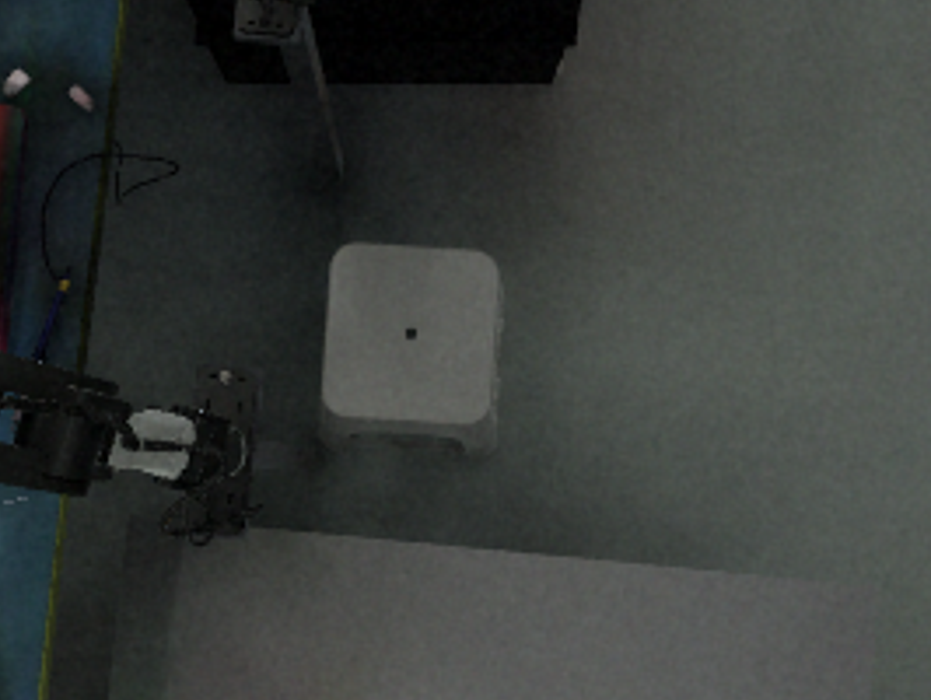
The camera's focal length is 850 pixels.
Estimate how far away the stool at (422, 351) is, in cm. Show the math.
True span ≈ 27.8 cm
Opposite edges: (326, 345), (499, 356)
Span in pixels = √((499 - 326)² + (356 - 345)²) = 173 px
Distance from the camera = focal length · true span / span in pixels = 850 · 27.8 / 173 = 136.6 cm
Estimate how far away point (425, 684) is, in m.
1.287
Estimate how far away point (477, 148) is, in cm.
183.6
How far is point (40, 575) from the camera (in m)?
1.029
